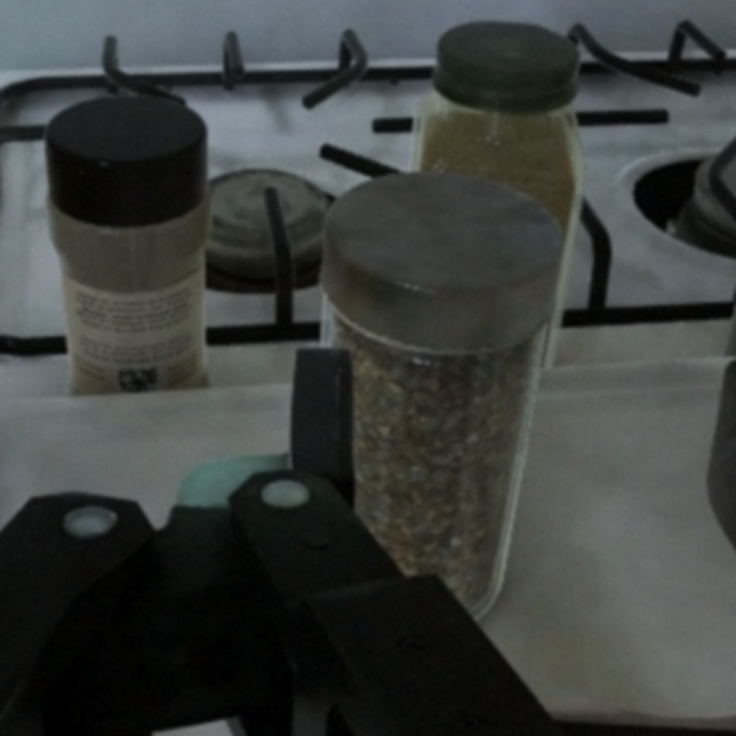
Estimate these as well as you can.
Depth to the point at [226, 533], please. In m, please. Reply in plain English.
Measured from the camera, the point at [226, 533] is 0.125 metres away.
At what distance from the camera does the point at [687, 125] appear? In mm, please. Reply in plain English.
Along the camera's viewing axis, the point at [687, 125] is 653 millimetres out.
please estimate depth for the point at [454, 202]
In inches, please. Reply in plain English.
Looking through the camera, the point at [454, 202] is about 9.4 inches away.
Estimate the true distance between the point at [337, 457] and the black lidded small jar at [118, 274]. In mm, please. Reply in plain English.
Taking depth into account, the point at [337, 457] and the black lidded small jar at [118, 274] are 207 millimetres apart.
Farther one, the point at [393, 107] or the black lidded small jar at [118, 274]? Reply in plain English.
Out of the point at [393, 107] and the black lidded small jar at [118, 274], the one further from the camera is the point at [393, 107].
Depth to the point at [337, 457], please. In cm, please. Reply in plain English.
The point at [337, 457] has a depth from the camera of 13.5 centimetres.
